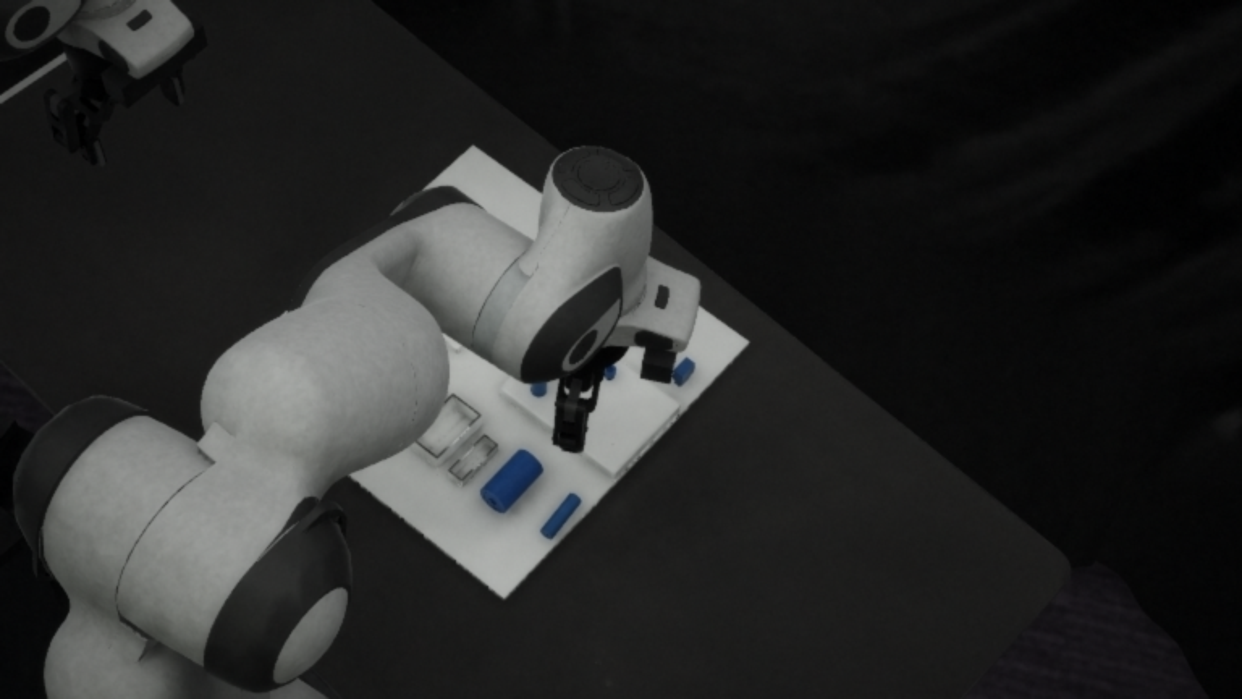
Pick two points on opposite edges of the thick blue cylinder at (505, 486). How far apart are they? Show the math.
Real size ≈ 6.6 cm
Edge pixels: (488, 506), (534, 456)
Size in the image = √((534 − 488)² + (506 − 456)²) = 68 px
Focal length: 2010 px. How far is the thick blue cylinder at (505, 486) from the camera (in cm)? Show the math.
Distance from the camera = focal length × real size / size in the image = 2010 × 6.6 / 68 = 195.1 cm
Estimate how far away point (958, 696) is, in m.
1.898
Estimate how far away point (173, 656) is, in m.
1.216
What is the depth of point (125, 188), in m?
2.160
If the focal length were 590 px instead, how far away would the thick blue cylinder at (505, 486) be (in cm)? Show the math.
Distance from the camera = focal length × real size / size in the image = 590 × 6.6 / 68 = 57.3 cm
